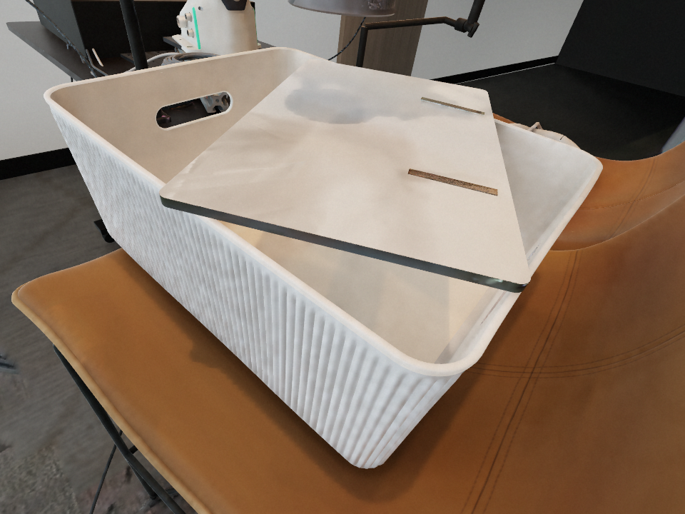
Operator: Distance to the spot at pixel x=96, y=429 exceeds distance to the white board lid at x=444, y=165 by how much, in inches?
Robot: 25.3
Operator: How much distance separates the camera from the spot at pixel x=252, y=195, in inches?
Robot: 7.9
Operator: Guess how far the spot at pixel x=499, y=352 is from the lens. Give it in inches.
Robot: 13.1
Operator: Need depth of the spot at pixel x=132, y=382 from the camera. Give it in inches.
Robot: 10.4
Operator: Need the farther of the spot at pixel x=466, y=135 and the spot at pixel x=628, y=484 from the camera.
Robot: spot at pixel x=466, y=135
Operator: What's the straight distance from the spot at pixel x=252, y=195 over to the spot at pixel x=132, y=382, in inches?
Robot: 7.1
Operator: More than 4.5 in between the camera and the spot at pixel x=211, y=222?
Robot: Yes.
